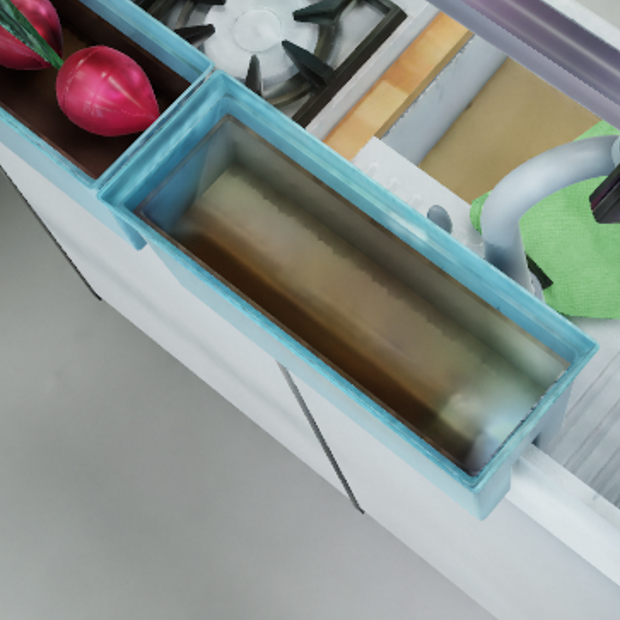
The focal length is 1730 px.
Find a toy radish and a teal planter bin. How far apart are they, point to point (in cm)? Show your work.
Toy radish: at (125, 98), depth ≈ 94.9 cm
Teal planter bin: at (277, 263), depth ≈ 95.7 cm
Offset in the image plane ≈ 12.3 cm
Depth offset = 95.7 − 94.9 = 0.8 cm
Straight-line distance = √(offset in the image plane² + depth offset²) = √(12.3² + 0.8²) = 12.3 cm
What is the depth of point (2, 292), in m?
1.729
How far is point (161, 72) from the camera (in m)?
0.978
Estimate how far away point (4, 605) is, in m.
1.608
